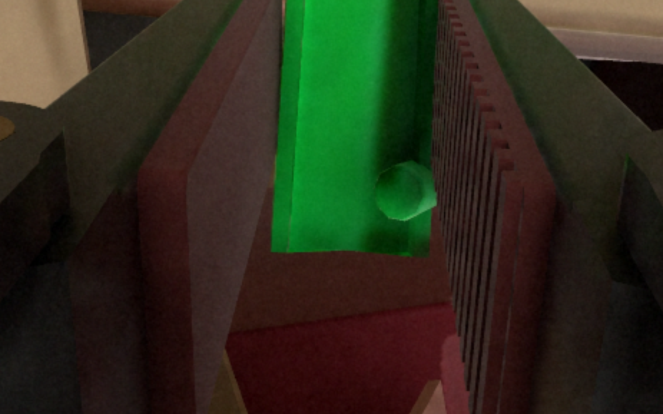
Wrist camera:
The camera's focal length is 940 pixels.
**For this image, determine the depth of the surface at (29, 36). (in millimetres) Number only.**
169

**Distance to the surface at (342, 194) exceeds distance to the surface at (513, 238) by how much in millimetres? Number only.**
65

**Who's closer to the camera, the surface at (437, 298) or the surface at (324, 32)?**
surface at (324, 32)

**distance camera the surface at (254, 191)
(in millimetres) Number only.**
97

**What depth would a depth sensor at the camera report for the surface at (308, 19) in millimetres? Number only.**
121

**How long would a straight line from the surface at (513, 238) to the surface at (29, 36) be in millimetres? Number only.**
131

